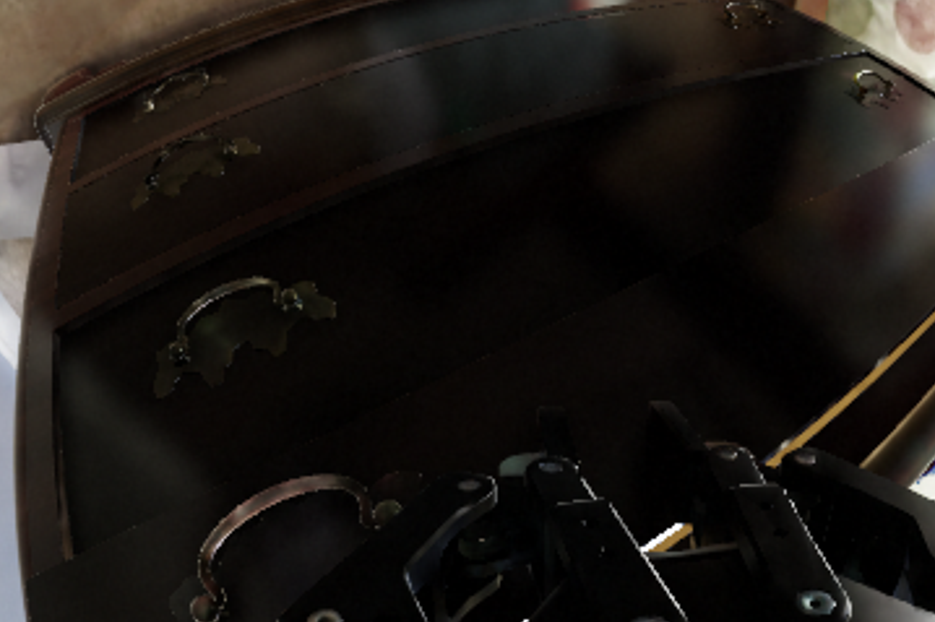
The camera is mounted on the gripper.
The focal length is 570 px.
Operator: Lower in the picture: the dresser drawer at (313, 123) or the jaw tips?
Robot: the jaw tips
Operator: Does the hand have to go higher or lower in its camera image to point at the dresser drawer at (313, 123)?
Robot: up
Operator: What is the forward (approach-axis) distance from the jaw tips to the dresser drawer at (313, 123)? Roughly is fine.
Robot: 25 cm
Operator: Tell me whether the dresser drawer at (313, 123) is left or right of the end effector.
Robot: left
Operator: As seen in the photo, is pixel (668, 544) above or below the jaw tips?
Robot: below
